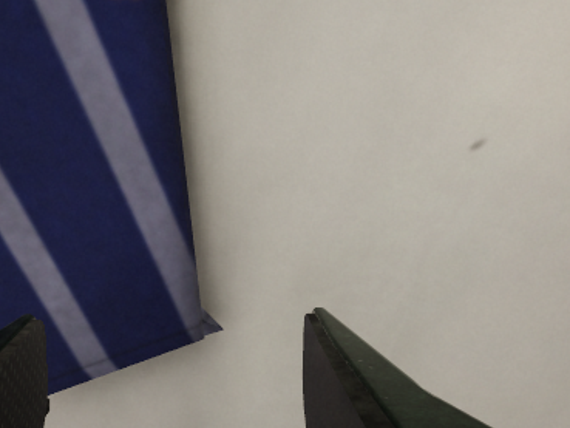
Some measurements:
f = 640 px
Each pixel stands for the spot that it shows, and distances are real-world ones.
| range point x=87, y=192 to point x=539, y=275 | 0.12 m |
| true distance point x=53, y=73 to point x=309, y=373 | 0.07 m |
| farther from camera (point x=87, y=192 vs point x=539, y=275) | point x=539, y=275 |
| range to point x=309, y=373 | 0.08 m |
